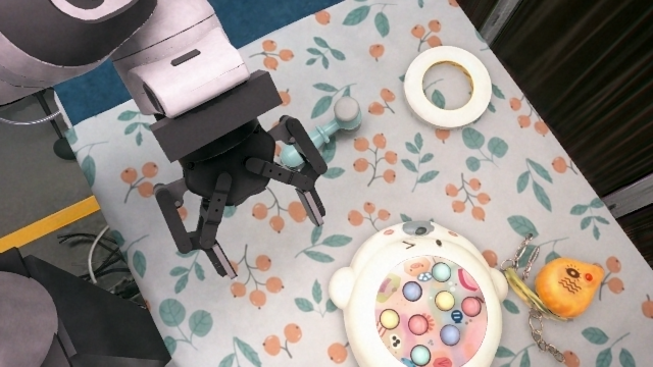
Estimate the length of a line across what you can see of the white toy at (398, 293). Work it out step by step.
Physical span ≈ 22.8 cm
Opposite edges: (329, 293), (507, 293)
Span in pixels = 507 − 329 = 178 px
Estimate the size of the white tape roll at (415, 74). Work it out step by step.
Physical span ≈ 12.8 cm
Opposite edges: (408, 68), (486, 107)
Span in pixels = √((486 − 408)² + (107 − 68)²) = 87 px
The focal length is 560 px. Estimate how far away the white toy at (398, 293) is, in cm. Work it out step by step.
Depth = focal length × physical span / span in pixels = 560 × 22.8 / 178 = 71.7 cm
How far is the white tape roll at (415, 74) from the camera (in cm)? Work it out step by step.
Depth = focal length × physical span / span in pixels = 560 × 12.8 / 87 = 82.4 cm
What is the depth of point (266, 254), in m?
0.733
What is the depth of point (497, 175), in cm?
79.7
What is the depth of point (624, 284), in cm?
76.0
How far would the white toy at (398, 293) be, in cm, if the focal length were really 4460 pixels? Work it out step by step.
Depth = focal length × physical span / span in pixels = 4460 × 22.8 / 178 = 571.3 cm
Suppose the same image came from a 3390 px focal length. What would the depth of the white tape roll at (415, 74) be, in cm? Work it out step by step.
Depth = focal length × physical span / span in pixels = 3390 × 12.8 / 87 = 498.8 cm
